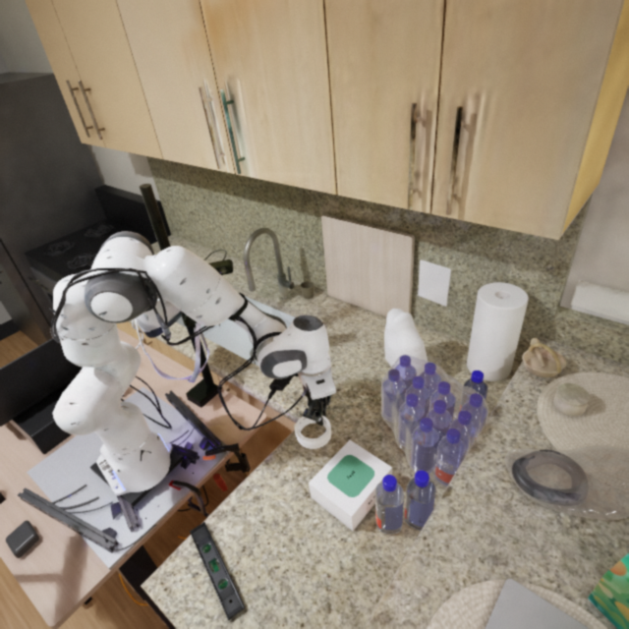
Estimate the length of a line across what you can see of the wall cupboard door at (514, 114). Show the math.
Real size ~ 27.5 cm
Endpoints: (439, 109), (592, 120)
Apparent size = sqrt((592 - 439)**2 + (120 - 109)**2) = 153 px
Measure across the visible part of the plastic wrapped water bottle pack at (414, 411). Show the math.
Real size ~ 27.7 cm
Endpoints: (381, 391), (470, 446)
Apparent size = sqrt((470 - 381)**2 + (446 - 391)**2) = 105 px
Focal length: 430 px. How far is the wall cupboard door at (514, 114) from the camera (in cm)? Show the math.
Depth = focal length * real size / apparent size = 430 * 27.5 / 153 = 77.3 cm
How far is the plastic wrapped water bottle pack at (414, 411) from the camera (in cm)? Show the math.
Depth = focal length * real size / apparent size = 430 * 27.7 / 105 = 113.4 cm
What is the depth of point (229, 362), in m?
1.553
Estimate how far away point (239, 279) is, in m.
2.012
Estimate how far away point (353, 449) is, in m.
1.129
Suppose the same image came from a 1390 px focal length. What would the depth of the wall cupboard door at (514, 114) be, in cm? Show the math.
Depth = focal length * real size / apparent size = 1390 * 27.5 / 153 = 249.8 cm
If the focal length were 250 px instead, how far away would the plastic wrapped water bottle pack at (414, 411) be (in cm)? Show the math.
Depth = focal length * real size / apparent size = 250 * 27.7 / 105 = 66.0 cm
